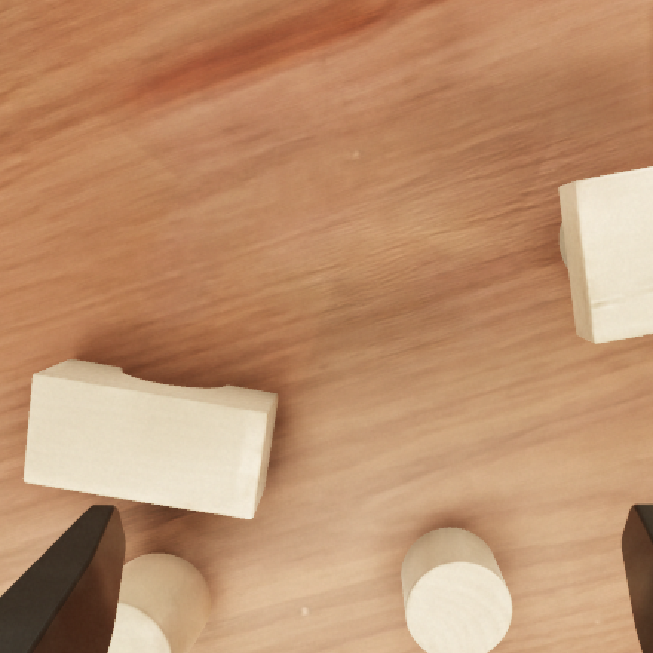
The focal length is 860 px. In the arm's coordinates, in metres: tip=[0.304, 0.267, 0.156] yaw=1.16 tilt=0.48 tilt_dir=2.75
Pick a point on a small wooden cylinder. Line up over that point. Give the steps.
Small wooden cylinder: pixel (441, 615)
Spot straight below the gripper: (369, 410)
Error right in the image ≈ 0.018 m
Error up in the image ≈ -0.050 m
Image right, in the arm's axes = (cos(yaw), sin(yaw)) = (cos(1.16), sin(1.16)) = (0.399, 0.917)
Image up, in the arm's axes = (-sin(yaw), cos(yaw)) = (-0.917, 0.399)
Move = error right × image right + error up × image up = 0.018 × (0.399, 0.917) + (-0.050) × (-0.917, 0.399) = (0.053, -0.003) m
Target = tip + move = (0.304, 0.267) + (0.053, -0.003) = (0.357, 0.264) m
Length of the move = √(0.053² + (-0.003)²) = 0.053 m
Lined up before moving (within 0.02 m)? 0.053 ≥ 0.02, so no
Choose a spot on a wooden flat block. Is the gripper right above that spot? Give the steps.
Wooden flat block: pixel (650, 218)
Spot straight below the gripper: (369, 410)
Error right in the image ≈ 0.048 m
Error up in the image ≈ 0.052 m
Image right, in the arm's axes = (cos(yaw), sin(yaw)) = (cos(1.16), sin(1.16)) = (0.399, 0.917)
Image up, in the arm's axes = (-sin(yaw), cos(yaw)) = (-0.917, 0.399)
Move = error right × image right + error up × image up = 0.048 × (0.399, 0.917) + 0.052 × (-0.917, 0.399) = (-0.029, 0.065) m
Target = tip + move = (0.304, 0.267) + (-0.029, 0.065) = (0.275, 0.332) m
Length of the move = √((-0.029)² + 0.065²) = 0.071 m
Lined up (within 0.02 m)? 0.071 ≥ 0.02, so no
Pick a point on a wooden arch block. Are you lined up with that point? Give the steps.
Wooden arch block: pixel (163, 428)
Spot straight below the gripper: (369, 410)
Error right in the image ≈ -0.054 m
Error up in the image ≈ 0.001 m
Image right, in the arm's axes = (cos(yaw), sin(yaw)) = (cos(1.16), sin(1.16)) = (0.399, 0.917)
Image up, in the arm's axes = (-sin(yaw), cos(yaw)) = (-0.917, 0.399)
Move = error right × image right + error up × image up = -0.054 × (0.399, 0.917) + 0.001 × (-0.917, 0.399) = (-0.022, -0.049) m
Target = tip + move = (0.304, 0.267) + (-0.022, -0.049) = (0.282, 0.218) m
Length of the move = √((-0.022)² + (-0.049)²) = 0.054 m
Lined up (within 0.02 m)? 0.054 ≥ 0.02, so no
